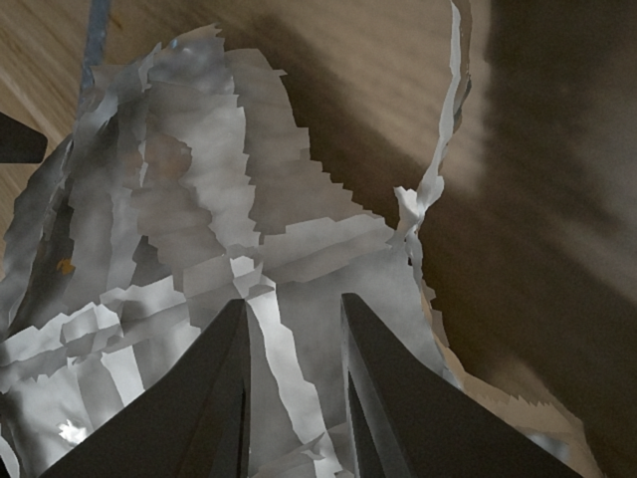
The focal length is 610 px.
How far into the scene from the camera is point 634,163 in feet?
0.43

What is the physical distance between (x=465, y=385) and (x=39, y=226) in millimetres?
124

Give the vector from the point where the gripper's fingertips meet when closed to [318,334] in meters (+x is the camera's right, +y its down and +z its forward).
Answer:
(0.005, 0.005, 0.017)

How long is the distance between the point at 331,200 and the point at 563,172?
56 millimetres

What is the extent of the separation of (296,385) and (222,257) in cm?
3.2

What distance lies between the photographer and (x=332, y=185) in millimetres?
162

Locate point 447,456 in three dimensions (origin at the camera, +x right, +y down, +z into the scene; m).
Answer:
(0.013, 0.022, 0.060)

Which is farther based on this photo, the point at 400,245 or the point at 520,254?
the point at 520,254

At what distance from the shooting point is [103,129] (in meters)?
0.17

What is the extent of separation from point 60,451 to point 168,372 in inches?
3.39

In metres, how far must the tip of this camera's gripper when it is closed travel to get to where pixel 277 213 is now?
0.04

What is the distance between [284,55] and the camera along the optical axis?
0.20m

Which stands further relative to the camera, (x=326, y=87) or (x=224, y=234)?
(x=326, y=87)

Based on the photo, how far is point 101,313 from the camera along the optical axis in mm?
135

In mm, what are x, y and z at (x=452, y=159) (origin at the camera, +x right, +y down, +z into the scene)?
(36, -21, 163)

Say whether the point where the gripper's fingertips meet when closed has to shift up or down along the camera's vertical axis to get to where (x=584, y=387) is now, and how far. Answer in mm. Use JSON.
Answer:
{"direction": "down", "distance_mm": 20}

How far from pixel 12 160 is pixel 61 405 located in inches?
2.99

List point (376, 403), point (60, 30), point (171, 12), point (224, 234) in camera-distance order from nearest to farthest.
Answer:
point (376, 403) < point (224, 234) < point (171, 12) < point (60, 30)

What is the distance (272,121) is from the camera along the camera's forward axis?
6.92 inches

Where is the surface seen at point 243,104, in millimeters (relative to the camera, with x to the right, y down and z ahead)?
(-22, -40, 178)

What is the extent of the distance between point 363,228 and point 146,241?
55 mm

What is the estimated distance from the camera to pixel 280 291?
0.14 metres

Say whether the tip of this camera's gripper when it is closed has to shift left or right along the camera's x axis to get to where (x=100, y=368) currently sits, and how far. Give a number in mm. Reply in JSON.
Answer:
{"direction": "left", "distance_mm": 44}

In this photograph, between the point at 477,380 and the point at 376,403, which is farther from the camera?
the point at 477,380

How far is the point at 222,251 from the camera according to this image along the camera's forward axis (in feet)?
0.46

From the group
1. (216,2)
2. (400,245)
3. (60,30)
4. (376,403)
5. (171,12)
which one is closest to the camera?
(376,403)

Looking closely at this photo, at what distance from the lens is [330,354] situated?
137mm
